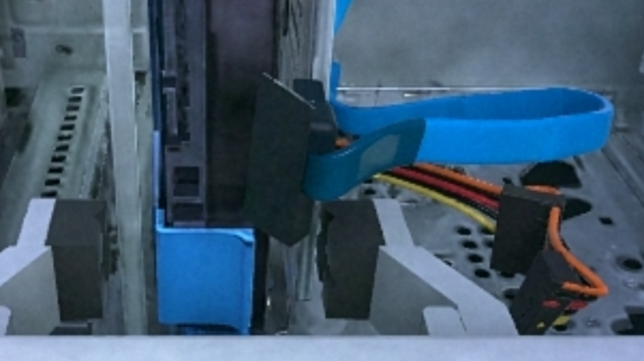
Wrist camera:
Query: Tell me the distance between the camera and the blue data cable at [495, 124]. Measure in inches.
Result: About 5.6 inches.
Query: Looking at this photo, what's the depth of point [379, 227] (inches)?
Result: About 6.2 inches.
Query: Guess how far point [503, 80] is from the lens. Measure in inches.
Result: About 13.4 inches.
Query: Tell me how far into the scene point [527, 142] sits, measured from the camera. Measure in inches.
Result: About 5.8 inches.
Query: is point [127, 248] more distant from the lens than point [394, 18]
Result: No.
